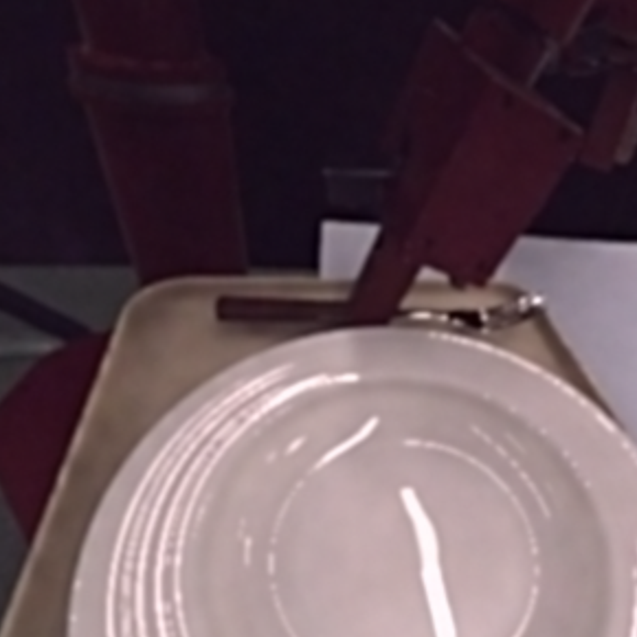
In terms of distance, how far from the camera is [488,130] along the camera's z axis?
0.529ft

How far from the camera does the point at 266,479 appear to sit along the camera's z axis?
20.7 cm

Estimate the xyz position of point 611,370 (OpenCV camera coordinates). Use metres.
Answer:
(0.207, 0.037, 0.277)

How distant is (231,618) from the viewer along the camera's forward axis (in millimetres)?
161

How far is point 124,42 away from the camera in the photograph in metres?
0.504

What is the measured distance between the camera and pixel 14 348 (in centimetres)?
132.1

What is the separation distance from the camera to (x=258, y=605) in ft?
0.555

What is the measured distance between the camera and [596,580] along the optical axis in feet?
0.483

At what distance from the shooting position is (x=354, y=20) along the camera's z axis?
120.1cm

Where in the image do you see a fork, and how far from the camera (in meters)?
[231, 313], 0.298 meters

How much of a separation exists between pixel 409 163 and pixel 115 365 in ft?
0.587

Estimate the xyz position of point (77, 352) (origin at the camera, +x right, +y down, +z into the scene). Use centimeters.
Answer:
(-36.1, 7.3, 95.9)
